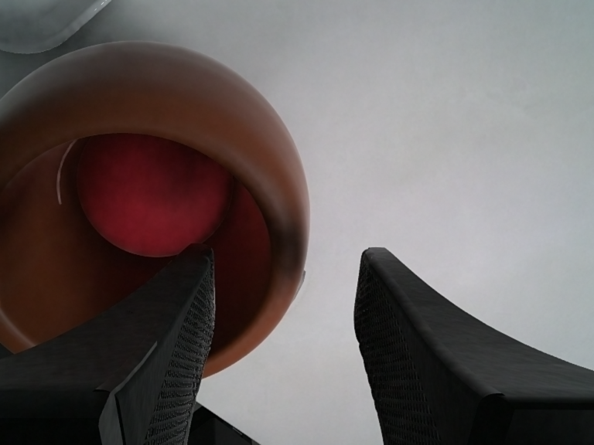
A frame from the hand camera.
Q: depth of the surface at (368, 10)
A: Approx. 0.207 m.
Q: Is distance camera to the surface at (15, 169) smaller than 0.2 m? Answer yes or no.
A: Yes.
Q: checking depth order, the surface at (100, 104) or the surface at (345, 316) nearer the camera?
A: The surface at (100, 104).
